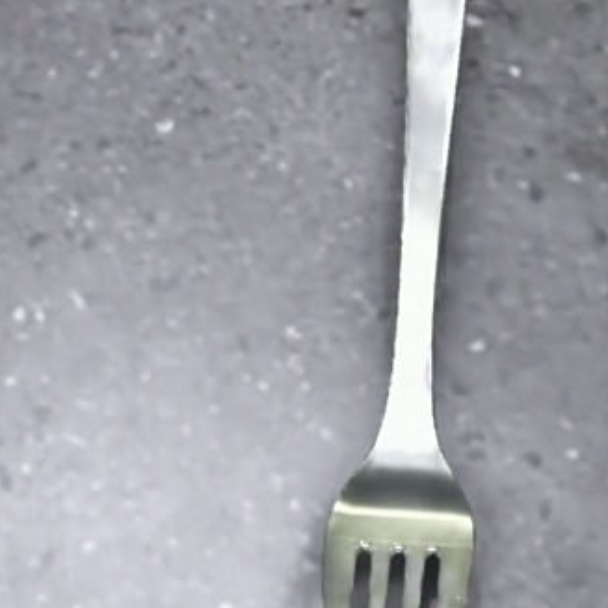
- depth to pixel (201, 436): 0.470 m
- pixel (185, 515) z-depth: 0.464 m
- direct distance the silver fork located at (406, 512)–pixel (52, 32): 0.111 m
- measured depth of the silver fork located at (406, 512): 0.457 m
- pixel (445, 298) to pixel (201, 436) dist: 0.047 m
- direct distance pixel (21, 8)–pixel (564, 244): 0.104 m
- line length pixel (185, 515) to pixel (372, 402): 0.036 m
